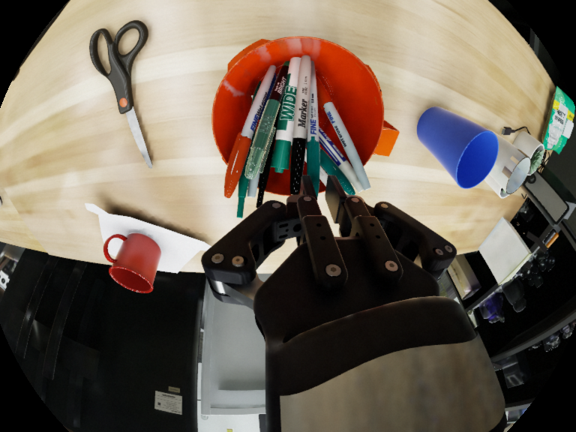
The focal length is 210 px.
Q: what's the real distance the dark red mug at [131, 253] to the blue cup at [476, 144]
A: Taking depth into account, the dark red mug at [131, 253] and the blue cup at [476, 144] are 528 mm apart.
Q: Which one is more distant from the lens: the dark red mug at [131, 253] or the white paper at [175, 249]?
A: Measured from the camera, the farther of the dark red mug at [131, 253] and the white paper at [175, 249] is the white paper.
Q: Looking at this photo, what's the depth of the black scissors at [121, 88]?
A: Relative to the camera, the black scissors at [121, 88] sits at a depth of 151 mm.
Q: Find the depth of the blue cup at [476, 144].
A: Relative to the camera, the blue cup at [476, 144] sits at a depth of 182 mm.
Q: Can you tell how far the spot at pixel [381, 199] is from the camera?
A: The distance from the camera to the spot at pixel [381, 199] is 319 mm.
